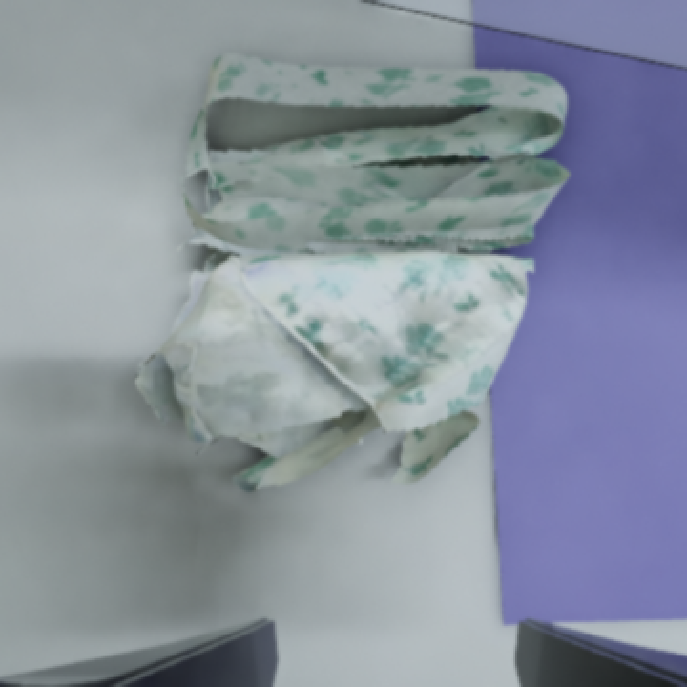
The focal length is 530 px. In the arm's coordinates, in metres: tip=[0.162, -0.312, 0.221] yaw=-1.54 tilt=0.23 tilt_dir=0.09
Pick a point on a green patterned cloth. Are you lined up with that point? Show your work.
Green patterned cloth: pixel (373, 277)
Spot straight below the gripper: (397, 432)
Gap right in the picture ≈ -0.009 m
Gap up in the picture ≈ 0.074 m
Picture right, in the arm's axes = (cos(yaw), sin(yaw)) = (cos(-1.54), sin(-1.54)) = (0.031, -1.000)
Picture up, in the arm's axes = (-sin(yaw), cos(yaw)) = (1.000, 0.031)
Move = gap right × picture right + gap up × picture up = -0.009 × (0.031, -1.000) + 0.074 × (1.000, 0.031) = (0.074, 0.011) m
New position = tip + move = (0.162, -0.312) + (0.074, 0.011) = (0.236, -0.301) m
Length of the move = √(0.074² + 0.011²) = 0.075 m
Lined up (within 0.02 m)? 0.075 ≥ 0.02, so no
